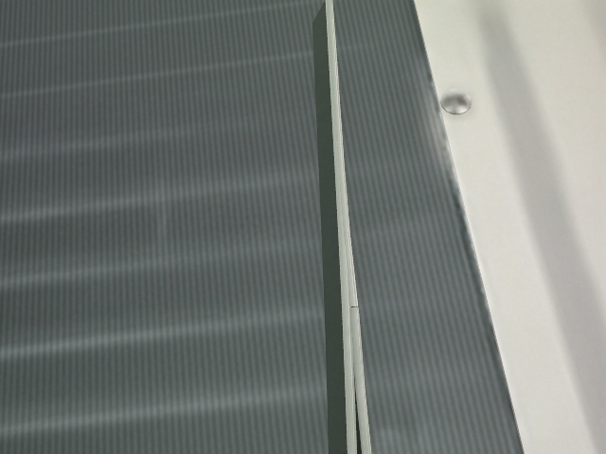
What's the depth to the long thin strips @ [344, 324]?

0.098 meters.

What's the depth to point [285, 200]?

0.210 meters.

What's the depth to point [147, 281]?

0.203 meters.

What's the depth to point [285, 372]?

0.189 meters.

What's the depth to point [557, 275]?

0.193 meters.

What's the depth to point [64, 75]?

0.235 meters.

